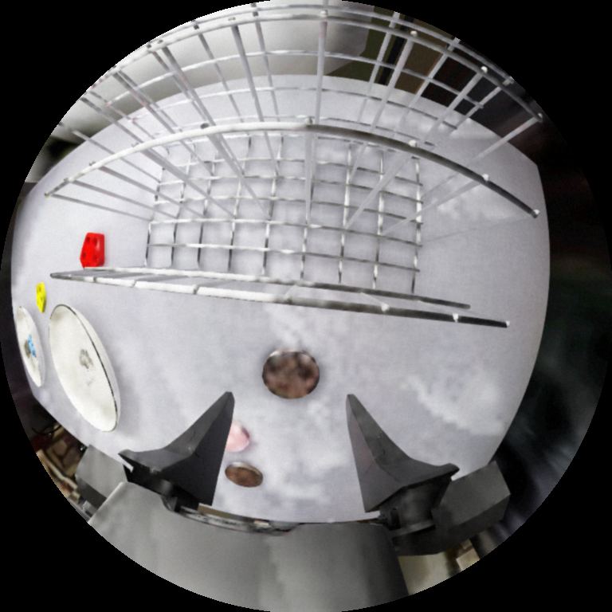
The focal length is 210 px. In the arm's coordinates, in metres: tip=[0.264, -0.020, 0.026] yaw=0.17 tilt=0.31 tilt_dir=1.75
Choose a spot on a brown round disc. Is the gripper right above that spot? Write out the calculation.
Brown round disc: pixel (287, 382)
Going straight down, the gripper lands at: (292, 373)
Error right in the picture ≈ -0.005 m
Error up in the picture ≈ -0.008 m
Picture right, in the arm's axes = (cos(yaw), sin(yaw)) = (cos(0.17), sin(0.17)) = (0.986, 0.169)
Picture up, in the arm's axes = (-sin(yaw), cos(yaw)) = (-0.169, 0.986)
Move = error right × picture right + error up × picture up = -0.005 × (0.986, 0.169) + (-0.008) × (-0.169, 0.986) = (-0.004, -0.009) m
New position = tip + move = (0.264, -0.020) + (-0.004, -0.009) = (0.260, -0.029) m
Distance to move = √((-0.004)² + (-0.009)²) = 0.010 m
Lined up (within 0.02 m)? 0.010 < 0.02, so yes
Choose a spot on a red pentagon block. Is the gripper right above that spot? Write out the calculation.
Red pentagon block: pixel (96, 245)
Going straight down, the gripper lands at: (292, 373)
Error right in the picture ≈ -0.231 m
Error up in the picture ≈ 0.123 m
Picture right, in the arm's axes = (cos(yaw), sin(yaw)) = (cos(0.17), sin(0.17)) = (0.986, 0.169)
Picture up, in the arm's axes = (-sin(yaw), cos(yaw)) = (-0.169, 0.986)
Move = error right × picture right + error up × picture up = -0.231 × (0.986, 0.169) + 0.123 × (-0.169, 0.986) = (-0.249, 0.082) m
New position = tip + move = (0.264, -0.020) + (-0.249, 0.082) = (0.015, 0.062) m
Distance to move = √((-0.249)² + 0.082²) = 0.262 m
Lined up (within 0.02 m)? 0.262 ≥ 0.02, so no
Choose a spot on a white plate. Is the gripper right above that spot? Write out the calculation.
White plate: pixel (96, 394)
Going straight down, the gripper lands at: (292, 373)
Error right in the picture ≈ -0.284 m
Error up in the picture ≈ -0.072 m
Picture right, in the arm's axes = (cos(yaw), sin(yaw)) = (cos(0.17), sin(0.17)) = (0.986, 0.169)
Picture up, in the arm's axes = (-sin(yaw), cos(yaw)) = (-0.169, 0.986)
Move = error right × picture right + error up × picture up = -0.284 × (0.986, 0.169) + (-0.072) × (-0.169, 0.986) = (-0.268, -0.119) m
New position = tip + move = (0.264, -0.020) + (-0.268, -0.119) = (-0.004, -0.139) m
Distance to move = √((-0.268)² + (-0.119)²) = 0.293 m
Lined up (within 0.02 m)? 0.293 ≥ 0.02, so no
